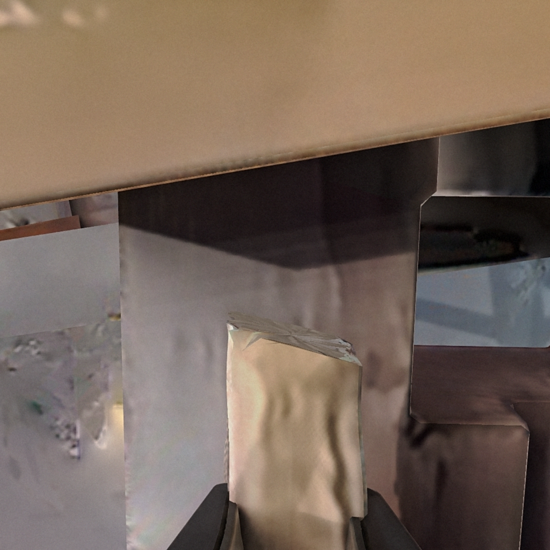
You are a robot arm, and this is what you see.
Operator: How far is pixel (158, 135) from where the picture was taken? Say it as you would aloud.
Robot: seventy millimetres
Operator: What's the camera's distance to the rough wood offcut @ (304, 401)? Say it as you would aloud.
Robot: eighty-four millimetres
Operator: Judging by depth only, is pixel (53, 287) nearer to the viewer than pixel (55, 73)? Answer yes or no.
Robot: no
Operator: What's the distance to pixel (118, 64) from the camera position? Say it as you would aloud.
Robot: sixty-nine millimetres
